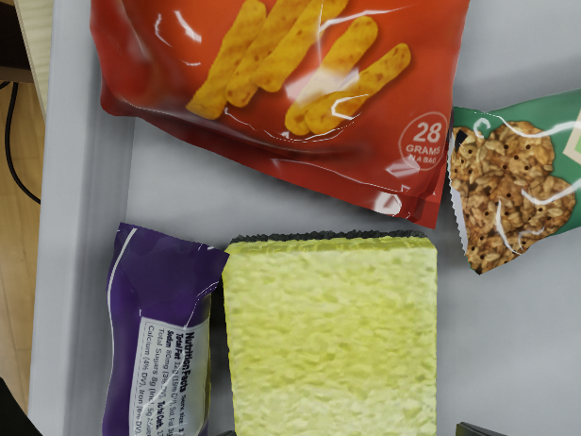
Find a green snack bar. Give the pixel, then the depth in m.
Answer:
[562,176], 0.119 m

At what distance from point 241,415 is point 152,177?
87 mm

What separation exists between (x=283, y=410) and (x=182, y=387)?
0.114 ft

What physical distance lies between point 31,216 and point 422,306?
1001 millimetres

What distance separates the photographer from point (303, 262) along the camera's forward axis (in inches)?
5.45

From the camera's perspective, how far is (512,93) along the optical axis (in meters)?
0.137

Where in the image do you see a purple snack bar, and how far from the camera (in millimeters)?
(174,325), 138 millimeters

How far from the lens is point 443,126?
118mm

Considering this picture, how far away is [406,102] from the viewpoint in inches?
4.31

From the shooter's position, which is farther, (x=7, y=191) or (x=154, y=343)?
(x=7, y=191)

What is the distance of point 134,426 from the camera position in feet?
0.474

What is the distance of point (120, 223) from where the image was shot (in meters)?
0.159

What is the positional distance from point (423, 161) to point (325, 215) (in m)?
0.046

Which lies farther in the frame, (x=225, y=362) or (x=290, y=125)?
(x=225, y=362)

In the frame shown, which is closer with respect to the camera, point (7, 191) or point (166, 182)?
point (166, 182)

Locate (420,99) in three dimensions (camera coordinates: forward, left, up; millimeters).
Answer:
(110, -36, 32)

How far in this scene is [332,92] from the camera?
0.104m

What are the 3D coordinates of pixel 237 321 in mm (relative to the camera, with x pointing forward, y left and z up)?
(146, 16, -33)

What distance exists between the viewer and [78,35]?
0.431ft
